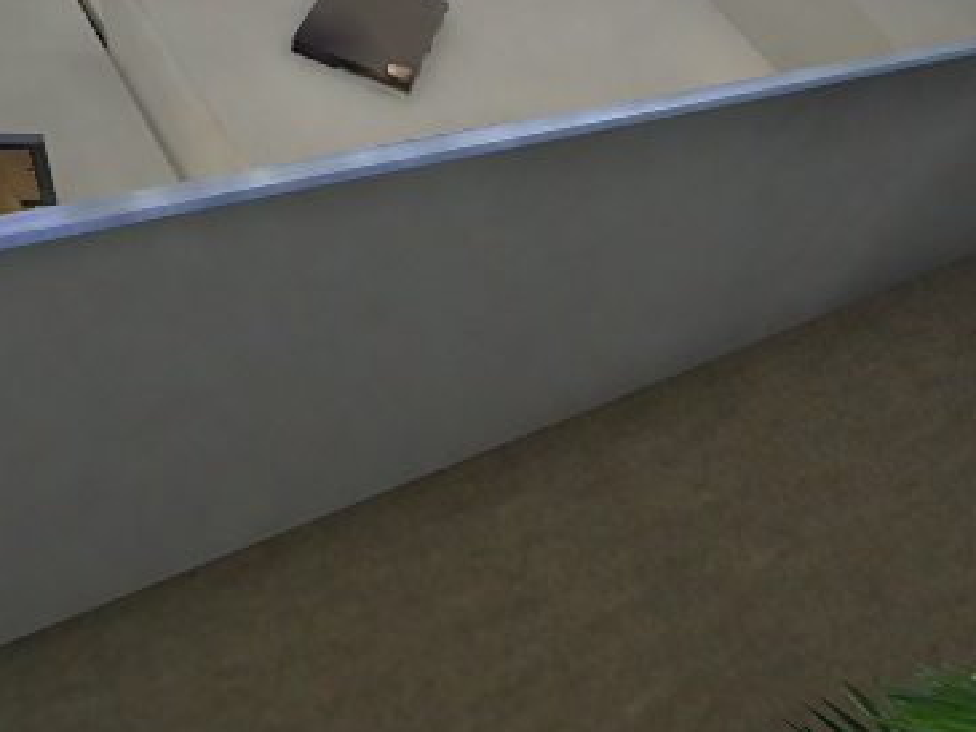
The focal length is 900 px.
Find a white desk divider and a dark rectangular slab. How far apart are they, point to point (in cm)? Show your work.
White desk divider: at (201, 145), depth ≈ 126.8 cm
Dark rectangular slab: at (399, 30), depth ≈ 173.5 cm
Difference in the image plane ≈ 43.3 cm
Depth difference = 173.5 − 126.8 = 46.7 cm
Straight-line distance = √(difference in the image plane² + depth difference²) = √(43.3² + 46.7²) = 63.7 cm
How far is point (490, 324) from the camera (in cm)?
170.4
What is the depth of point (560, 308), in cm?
180.9
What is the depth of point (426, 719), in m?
1.85
